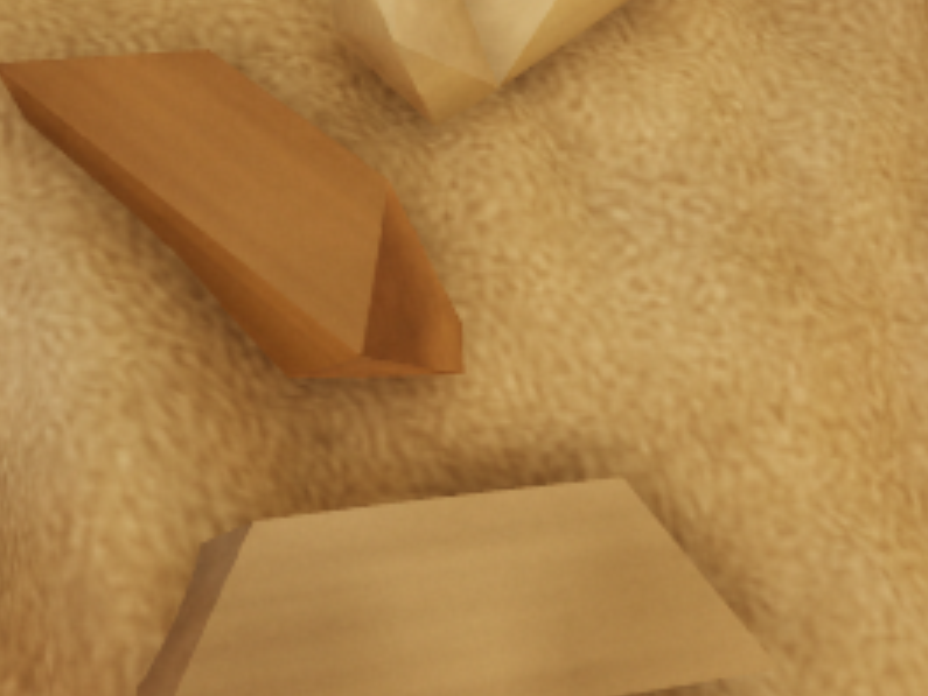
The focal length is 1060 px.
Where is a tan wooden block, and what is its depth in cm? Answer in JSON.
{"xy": [386, 578], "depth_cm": 9.6}
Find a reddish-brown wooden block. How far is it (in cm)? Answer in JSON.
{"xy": [194, 141], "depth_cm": 12.4}
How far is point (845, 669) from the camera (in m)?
0.120
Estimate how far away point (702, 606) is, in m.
0.103
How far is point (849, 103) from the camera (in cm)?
15.3
